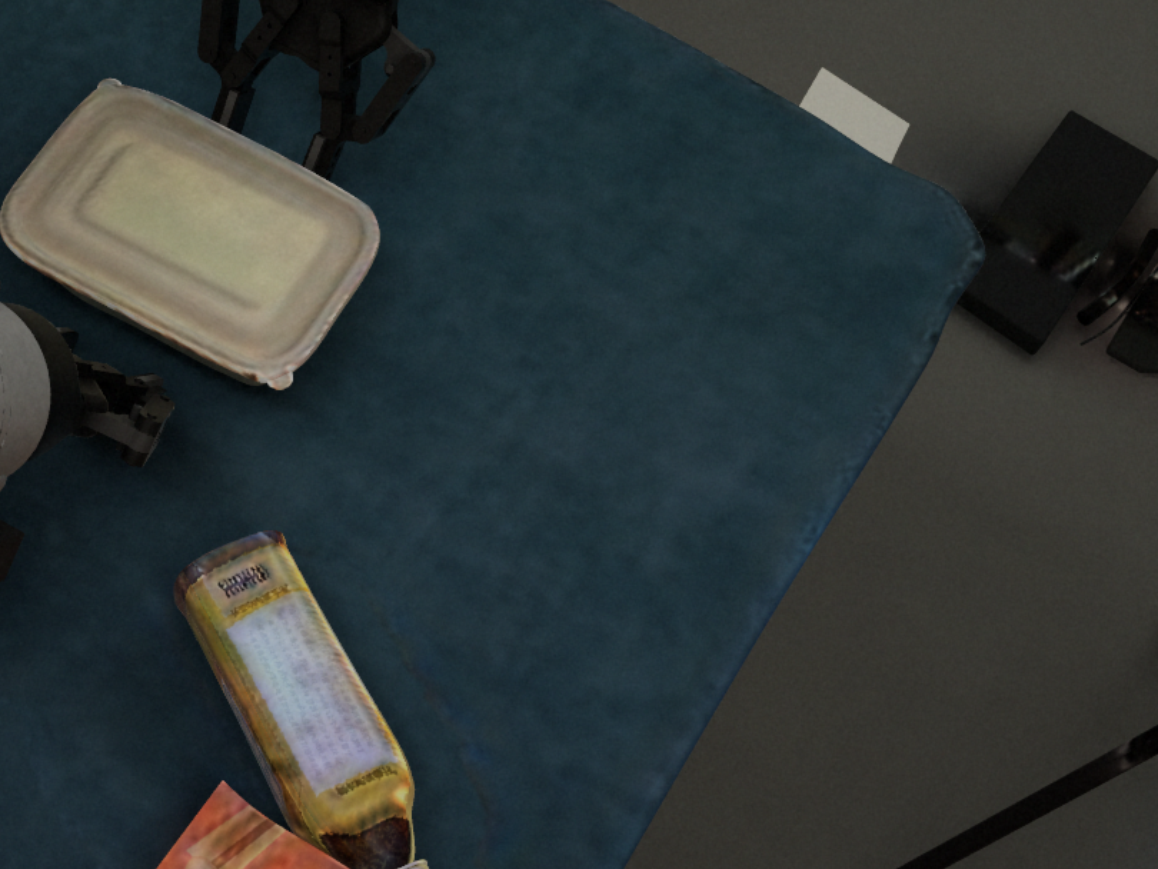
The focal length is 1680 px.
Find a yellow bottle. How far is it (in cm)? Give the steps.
Location: (239, 593)
Endpoints: (247, 740), (362, 681)
Size in the image = sqrt((362 - 247)**2 + (740 - 681)**2) = 129 px
Actual size ~ 6.3 cm
Distance = focal length * actual size / size in the image = 1680 * 6.3 / 129 = 82.0 cm
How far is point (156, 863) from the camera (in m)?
0.82
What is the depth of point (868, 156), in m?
1.03
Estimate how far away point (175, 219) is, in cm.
90.3
